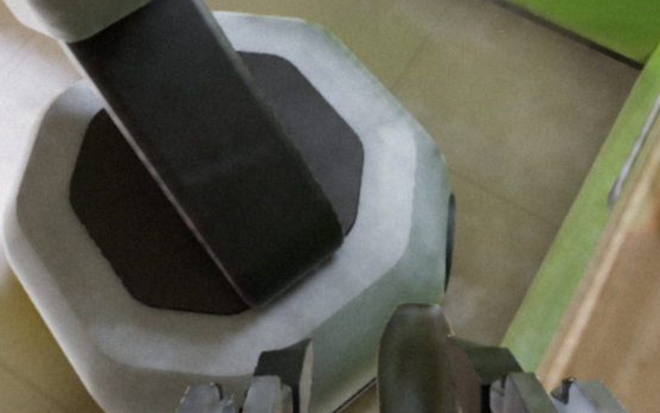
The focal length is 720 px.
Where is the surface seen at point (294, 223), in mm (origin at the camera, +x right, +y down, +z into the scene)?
(-36, 17, 726)

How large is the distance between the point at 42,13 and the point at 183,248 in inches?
19.78

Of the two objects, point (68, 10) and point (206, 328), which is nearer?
point (68, 10)

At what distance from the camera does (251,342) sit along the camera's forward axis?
2.493 feet

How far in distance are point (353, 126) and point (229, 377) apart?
31.9cm

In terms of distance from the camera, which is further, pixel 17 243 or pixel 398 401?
pixel 17 243

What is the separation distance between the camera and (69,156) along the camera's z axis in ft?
2.791

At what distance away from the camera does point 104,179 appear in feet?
2.732

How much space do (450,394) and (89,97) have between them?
2.423ft

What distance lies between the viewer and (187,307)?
0.771 meters

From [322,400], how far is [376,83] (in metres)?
0.393

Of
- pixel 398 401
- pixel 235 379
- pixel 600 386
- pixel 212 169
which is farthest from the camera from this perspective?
pixel 235 379

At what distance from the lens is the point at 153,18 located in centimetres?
65.6

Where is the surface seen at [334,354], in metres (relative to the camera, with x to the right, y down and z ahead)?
(0.006, 0.162, 0.795)

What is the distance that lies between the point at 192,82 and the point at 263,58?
23.0 centimetres

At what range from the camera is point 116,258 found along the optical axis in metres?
0.795

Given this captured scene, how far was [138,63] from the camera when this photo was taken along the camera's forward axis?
0.657 m

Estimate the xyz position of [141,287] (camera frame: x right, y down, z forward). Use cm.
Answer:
(-20.2, 8.7, 78.1)

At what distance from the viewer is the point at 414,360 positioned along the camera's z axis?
0.257 m

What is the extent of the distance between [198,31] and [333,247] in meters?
0.261

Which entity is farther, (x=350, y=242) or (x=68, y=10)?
(x=350, y=242)

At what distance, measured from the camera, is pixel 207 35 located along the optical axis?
26.56 inches

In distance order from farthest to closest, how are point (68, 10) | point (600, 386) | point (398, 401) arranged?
point (68, 10), point (398, 401), point (600, 386)
